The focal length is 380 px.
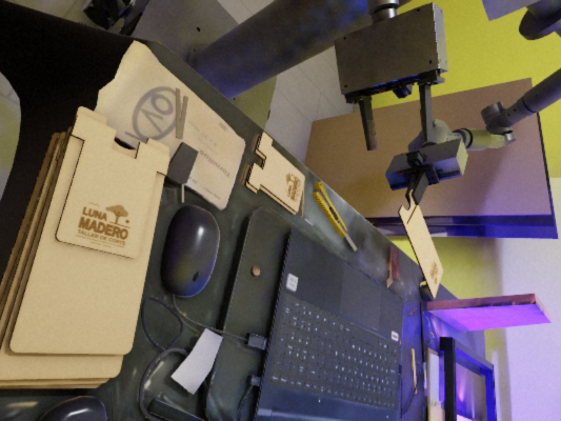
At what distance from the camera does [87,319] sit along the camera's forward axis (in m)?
0.30

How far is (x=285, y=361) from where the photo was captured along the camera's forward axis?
47.0cm

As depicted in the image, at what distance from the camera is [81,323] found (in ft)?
0.97

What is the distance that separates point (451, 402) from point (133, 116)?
90.8 cm

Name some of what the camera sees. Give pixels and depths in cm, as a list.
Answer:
- flat cream packet [148,95]: 39.9 cm
- black laptop [341,344]: 56.5 cm
- large tan panel [409,216]: 67.8 cm

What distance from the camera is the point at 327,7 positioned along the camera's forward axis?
80.0cm

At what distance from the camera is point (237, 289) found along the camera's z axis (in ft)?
1.46

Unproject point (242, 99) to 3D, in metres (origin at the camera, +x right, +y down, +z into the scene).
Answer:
(-0.123, -0.362, 1.231)

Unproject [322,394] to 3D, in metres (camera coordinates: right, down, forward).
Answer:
(0.058, 0.252, 0.514)

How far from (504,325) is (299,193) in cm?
71.2

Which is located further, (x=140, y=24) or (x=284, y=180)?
(x=140, y=24)

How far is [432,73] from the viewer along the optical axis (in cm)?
49.3

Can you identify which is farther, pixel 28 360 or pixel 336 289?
pixel 336 289

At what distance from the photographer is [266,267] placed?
0.49 metres

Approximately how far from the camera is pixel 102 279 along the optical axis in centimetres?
31.2

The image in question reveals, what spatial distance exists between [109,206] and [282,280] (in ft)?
0.79

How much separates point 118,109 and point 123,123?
0.044ft

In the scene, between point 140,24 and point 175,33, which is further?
point 175,33
